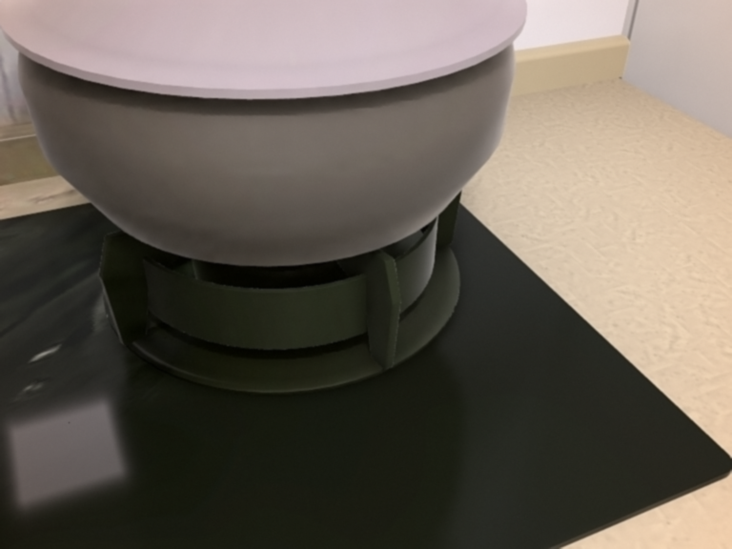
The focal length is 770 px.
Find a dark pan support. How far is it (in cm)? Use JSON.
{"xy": [222, 316], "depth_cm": 41.6}
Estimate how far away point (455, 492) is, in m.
0.372
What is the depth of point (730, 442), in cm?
41.0
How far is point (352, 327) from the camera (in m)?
0.431
